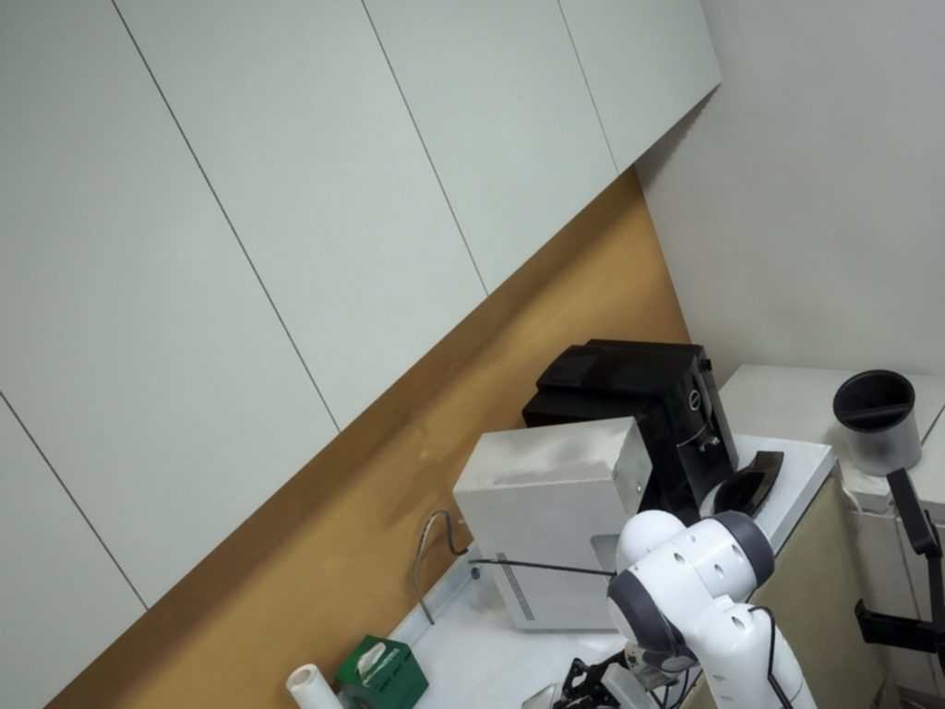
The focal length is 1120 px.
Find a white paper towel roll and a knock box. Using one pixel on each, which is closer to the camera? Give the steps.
White paper towel roll: pixel (301, 688), depth ≈ 203.5 cm
Knock box: pixel (869, 392), depth ≈ 250.9 cm
Comparison: 203.5 < 250.9
Closer to the camera: white paper towel roll
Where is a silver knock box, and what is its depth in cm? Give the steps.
Pixel: (881, 460)
Opposite edges: (851, 453), (919, 435)
Span in the image = √((919 - 851)² + (453 - 435)²) = 70 px
Actual span ≈ 14.6 cm
Distance from the camera = focal length × actual span / span in the image = 1120 × 14.6 / 70 = 233.6 cm
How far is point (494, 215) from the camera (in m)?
2.05
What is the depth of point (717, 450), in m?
2.40
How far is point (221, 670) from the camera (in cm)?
205.3
